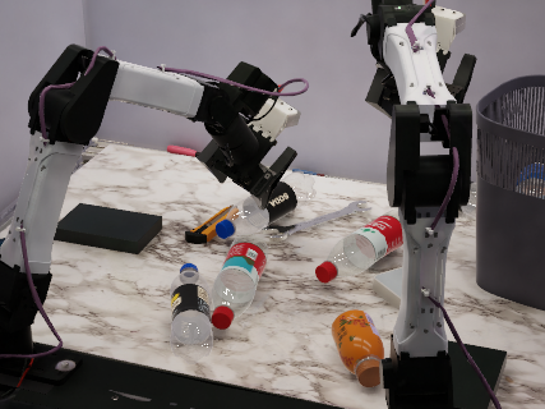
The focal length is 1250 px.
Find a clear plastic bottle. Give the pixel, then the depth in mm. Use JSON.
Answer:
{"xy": [235, 275], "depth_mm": 1934}

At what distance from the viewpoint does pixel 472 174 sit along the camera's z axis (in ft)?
7.640

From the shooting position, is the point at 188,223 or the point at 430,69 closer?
the point at 430,69

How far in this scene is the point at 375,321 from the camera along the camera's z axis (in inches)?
75.96

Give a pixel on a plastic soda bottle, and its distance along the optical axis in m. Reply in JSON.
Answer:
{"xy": [199, 336], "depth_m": 1.795}

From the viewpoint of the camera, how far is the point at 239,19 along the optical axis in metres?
2.367

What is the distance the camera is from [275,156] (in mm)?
2458

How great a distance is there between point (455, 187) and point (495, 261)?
1.745 feet

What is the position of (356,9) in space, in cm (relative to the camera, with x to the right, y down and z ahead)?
(15.3, -35.3, 227.2)

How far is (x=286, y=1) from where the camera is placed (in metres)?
2.316

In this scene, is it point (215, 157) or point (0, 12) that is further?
point (0, 12)

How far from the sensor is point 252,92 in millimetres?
1962

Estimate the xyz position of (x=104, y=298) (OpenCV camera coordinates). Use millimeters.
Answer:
(-268, 149, 1995)

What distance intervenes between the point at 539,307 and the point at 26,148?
1011 millimetres

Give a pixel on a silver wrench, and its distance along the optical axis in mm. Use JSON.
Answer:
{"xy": [281, 235], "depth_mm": 2163}

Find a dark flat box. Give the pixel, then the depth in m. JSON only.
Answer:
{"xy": [86, 230], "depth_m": 2.146}

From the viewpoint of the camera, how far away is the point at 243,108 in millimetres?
1960

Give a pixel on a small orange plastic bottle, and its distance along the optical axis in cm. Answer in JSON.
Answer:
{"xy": [354, 343], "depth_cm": 177.0}

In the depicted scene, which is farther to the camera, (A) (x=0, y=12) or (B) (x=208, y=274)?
(A) (x=0, y=12)

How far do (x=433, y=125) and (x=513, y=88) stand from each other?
0.624m

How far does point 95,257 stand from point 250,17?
1.852 ft

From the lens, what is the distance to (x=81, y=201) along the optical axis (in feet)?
7.571
